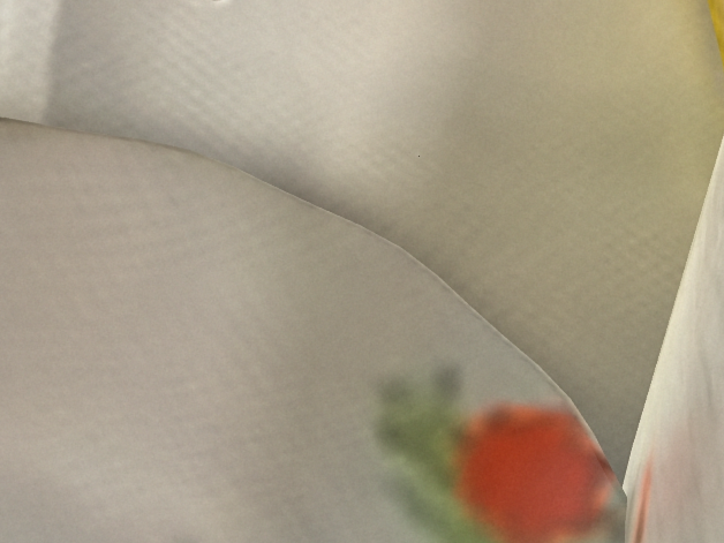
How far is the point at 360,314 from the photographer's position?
0.46 meters

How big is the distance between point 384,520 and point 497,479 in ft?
0.05

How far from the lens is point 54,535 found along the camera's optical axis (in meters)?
0.43

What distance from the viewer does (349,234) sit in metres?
0.46

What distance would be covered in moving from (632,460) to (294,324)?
0.05 metres

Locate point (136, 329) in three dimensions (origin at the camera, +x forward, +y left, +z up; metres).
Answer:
(0.453, 0.028, -0.007)

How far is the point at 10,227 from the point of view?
454 mm

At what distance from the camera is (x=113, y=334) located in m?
0.45

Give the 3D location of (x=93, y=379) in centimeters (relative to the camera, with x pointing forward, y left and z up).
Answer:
(44.9, 3.3, -1.4)

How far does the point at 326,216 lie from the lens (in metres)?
0.46

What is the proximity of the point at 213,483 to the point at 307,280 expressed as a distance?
3.0 cm

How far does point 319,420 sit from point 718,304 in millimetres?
75

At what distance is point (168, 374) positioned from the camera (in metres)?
0.45

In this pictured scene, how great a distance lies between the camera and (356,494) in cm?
44.5

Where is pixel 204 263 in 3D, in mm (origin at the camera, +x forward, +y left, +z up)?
(457, 20, 1)

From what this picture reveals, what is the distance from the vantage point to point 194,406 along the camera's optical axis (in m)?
0.45

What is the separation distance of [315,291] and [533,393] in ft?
0.10

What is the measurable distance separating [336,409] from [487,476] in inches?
0.83
